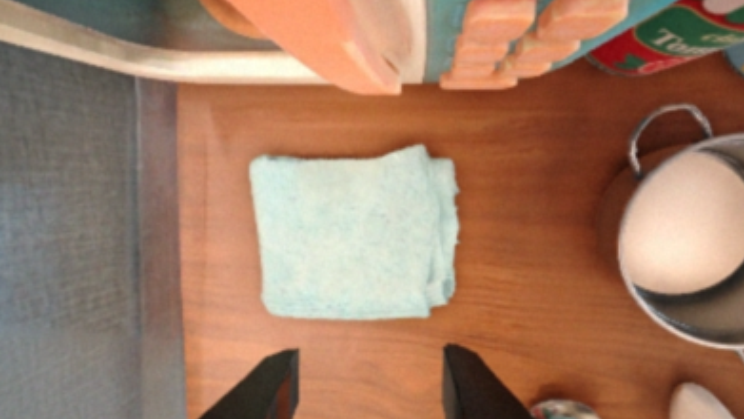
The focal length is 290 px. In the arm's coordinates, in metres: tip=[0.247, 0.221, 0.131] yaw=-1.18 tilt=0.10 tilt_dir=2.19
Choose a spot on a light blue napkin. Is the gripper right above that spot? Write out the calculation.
Light blue napkin: pixel (322, 221)
Spot straight below the gripper: (388, 292)
Gap right in the picture ≈ -0.041 m
Gap up in the picture ≈ 0.041 m
Picture right, in the arm's axes = (cos(yaw), sin(yaw)) = (cos(-1.18), sin(-1.18)) = (0.381, -0.925)
Picture up, in the arm's axes = (-sin(yaw), cos(yaw)) = (0.925, 0.381)
Move = gap right · picture right + gap up · picture up = -0.041 · (0.381, -0.925) + 0.041 · (0.925, 0.381) = (0.022, 0.054) m
Goal = tip + move = (0.247, 0.221) + (0.022, 0.054) = (0.269, 0.275) m
Length of the move = √(0.022² + 0.054²) = 0.058 m
Lined up (within 0.02 m)? 0.058 ≥ 0.02, so no
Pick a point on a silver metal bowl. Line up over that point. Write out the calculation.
Silver metal bowl: pixel (733, 261)
Spot straight below the gripper: (388, 292)
Gap right in the picture ≈ 0.190 m
Gap up in the picture ≈ 0.021 m
Picture right, in the arm's axes = (cos(yaw), sin(yaw)) = (cos(-1.18), sin(-1.18)) = (0.381, -0.925)
Picture up, in the arm's axes = (-sin(yaw), cos(yaw)) = (0.925, 0.381)
Move = gap right · picture right + gap up · picture up = 0.190 · (0.381, -0.925) + 0.021 · (0.925, 0.381) = (0.092, -0.168) m
Goal = tip + move = (0.247, 0.221) + (0.092, -0.168) = (0.339, 0.053) m
Length of the move = √(0.092² + (-0.168)²) = 0.192 m
Lined up before moving (within 0.02 m)? 0.192 ≥ 0.02, so no
